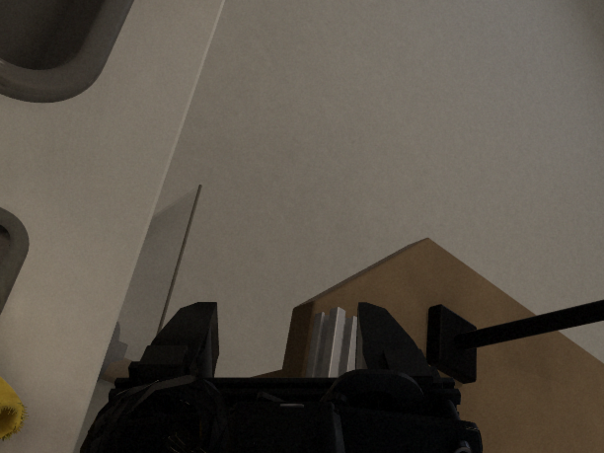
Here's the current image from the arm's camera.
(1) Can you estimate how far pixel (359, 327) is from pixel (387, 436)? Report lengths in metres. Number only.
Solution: 0.047
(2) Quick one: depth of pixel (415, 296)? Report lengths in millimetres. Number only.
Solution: 442
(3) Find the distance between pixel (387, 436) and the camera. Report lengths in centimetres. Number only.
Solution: 15.7
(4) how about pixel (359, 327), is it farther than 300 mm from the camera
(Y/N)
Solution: N
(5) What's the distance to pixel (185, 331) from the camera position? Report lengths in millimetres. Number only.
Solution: 192
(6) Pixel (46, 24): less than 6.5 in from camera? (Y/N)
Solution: N
